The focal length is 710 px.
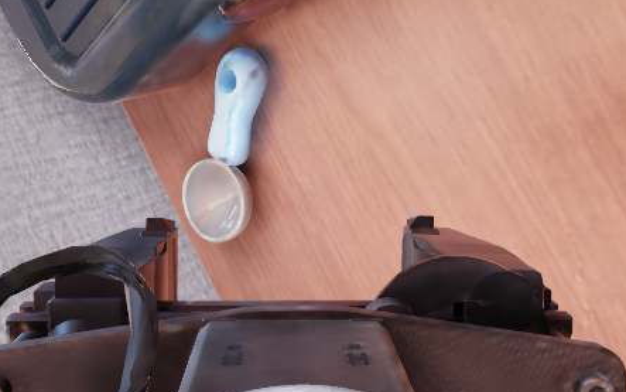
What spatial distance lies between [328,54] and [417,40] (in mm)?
38

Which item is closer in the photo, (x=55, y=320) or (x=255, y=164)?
(x=55, y=320)

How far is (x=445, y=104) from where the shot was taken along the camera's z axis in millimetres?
247

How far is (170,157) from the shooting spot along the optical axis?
341 mm

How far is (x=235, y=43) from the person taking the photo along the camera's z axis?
0.969ft

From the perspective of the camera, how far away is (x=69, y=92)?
11.77 inches

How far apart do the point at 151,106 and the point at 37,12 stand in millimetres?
67

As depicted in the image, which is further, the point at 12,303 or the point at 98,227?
the point at 98,227

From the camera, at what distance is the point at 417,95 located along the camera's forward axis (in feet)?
0.83

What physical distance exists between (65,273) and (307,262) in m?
0.23

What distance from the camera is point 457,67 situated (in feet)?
0.79

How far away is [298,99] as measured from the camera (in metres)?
0.28

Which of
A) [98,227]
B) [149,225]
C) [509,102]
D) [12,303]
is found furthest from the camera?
[98,227]

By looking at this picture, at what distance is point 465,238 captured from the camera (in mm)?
151

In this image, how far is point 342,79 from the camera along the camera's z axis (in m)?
0.27

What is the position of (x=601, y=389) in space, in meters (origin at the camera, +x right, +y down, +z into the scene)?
(0.043, 0.029, 0.108)

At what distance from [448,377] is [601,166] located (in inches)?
5.43

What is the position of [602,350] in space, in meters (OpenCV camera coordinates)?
(0.043, 0.023, 0.109)

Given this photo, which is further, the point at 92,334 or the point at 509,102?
the point at 509,102

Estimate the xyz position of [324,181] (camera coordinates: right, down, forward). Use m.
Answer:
(0.005, -0.006, 0.289)

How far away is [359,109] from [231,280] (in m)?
0.12

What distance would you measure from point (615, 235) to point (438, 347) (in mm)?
141

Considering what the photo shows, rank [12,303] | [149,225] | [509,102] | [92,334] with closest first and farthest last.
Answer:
[92,334], [149,225], [509,102], [12,303]
